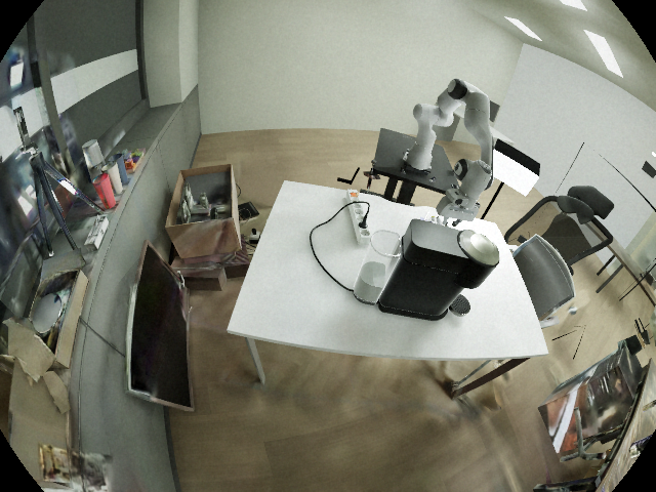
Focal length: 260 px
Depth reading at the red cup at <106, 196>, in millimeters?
805 millimeters
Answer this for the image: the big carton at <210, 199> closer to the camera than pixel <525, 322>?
No
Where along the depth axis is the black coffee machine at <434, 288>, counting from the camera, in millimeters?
688 millimeters
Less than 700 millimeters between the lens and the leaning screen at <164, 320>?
No
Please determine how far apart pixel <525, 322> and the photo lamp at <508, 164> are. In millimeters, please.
877 millimeters
